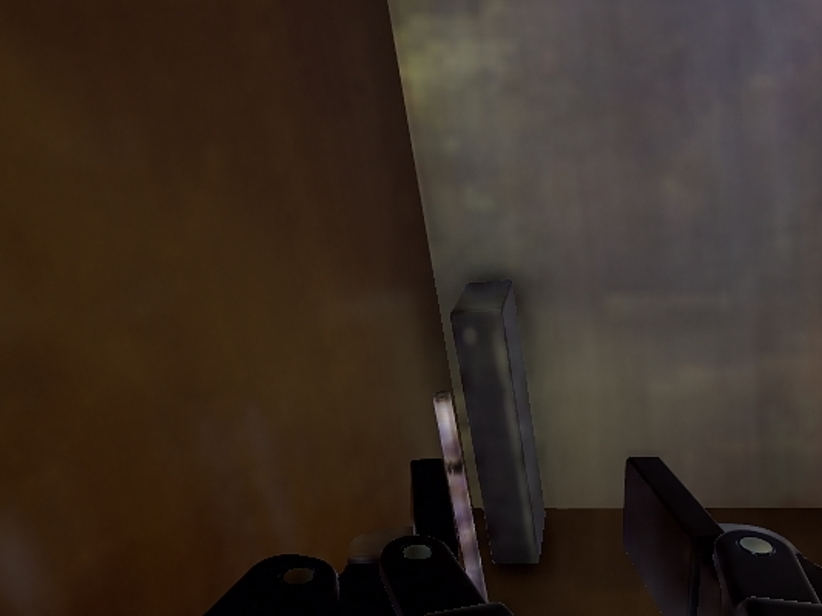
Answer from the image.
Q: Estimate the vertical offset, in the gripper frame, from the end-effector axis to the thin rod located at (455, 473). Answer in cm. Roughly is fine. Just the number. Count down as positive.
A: 2
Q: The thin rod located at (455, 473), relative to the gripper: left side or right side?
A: left
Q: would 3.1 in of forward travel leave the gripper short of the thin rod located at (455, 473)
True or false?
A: false
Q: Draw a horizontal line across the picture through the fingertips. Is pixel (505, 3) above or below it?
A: above
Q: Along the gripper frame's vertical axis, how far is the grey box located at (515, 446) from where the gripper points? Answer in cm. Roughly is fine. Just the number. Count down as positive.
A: 5
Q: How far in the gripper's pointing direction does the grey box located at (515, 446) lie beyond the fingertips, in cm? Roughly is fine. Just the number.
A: 15
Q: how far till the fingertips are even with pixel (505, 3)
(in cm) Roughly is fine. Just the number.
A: 17
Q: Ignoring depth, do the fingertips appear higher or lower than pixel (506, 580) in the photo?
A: higher
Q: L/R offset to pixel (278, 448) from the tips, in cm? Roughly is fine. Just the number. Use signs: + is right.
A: -6
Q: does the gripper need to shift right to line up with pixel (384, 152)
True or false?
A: false
